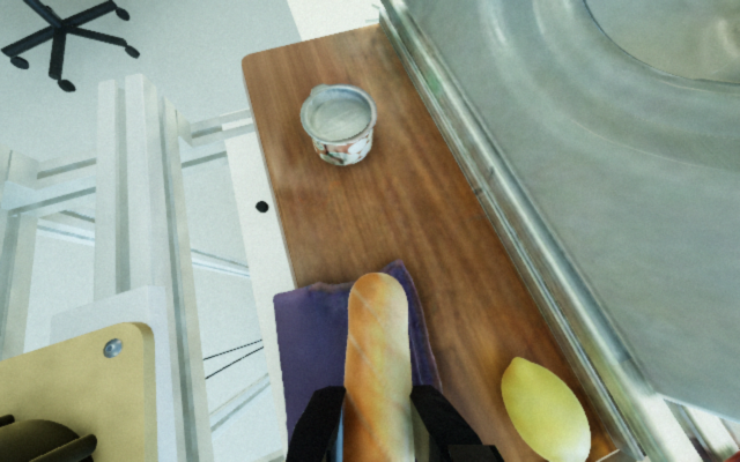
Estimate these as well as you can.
Looking at the yellow lemon at <537, 422> and the bread at <384, 412>, what sits nearer the lens is the bread.
The distance between the lens and the spot at <194, 300> is 173 millimetres.
In this photo, of the spot at <109, 281> and the round container at <341, 104>, the one closer to the camera is the spot at <109, 281>.
The spot at <28, 237> appears at a camera distance of 243 millimetres.
Between the spot at <674, 139> and the spot at <421, 220>, the one lying at greater depth is the spot at <421, 220>.
The distance between the lens and the spot at <446, 169> is 216 millimetres.
The spot at <194, 300> lies at a distance from the round container at <341, 104> of about 207 millimetres.
In this image, the depth of the spot at <598, 25> is roughly 128 millimetres.
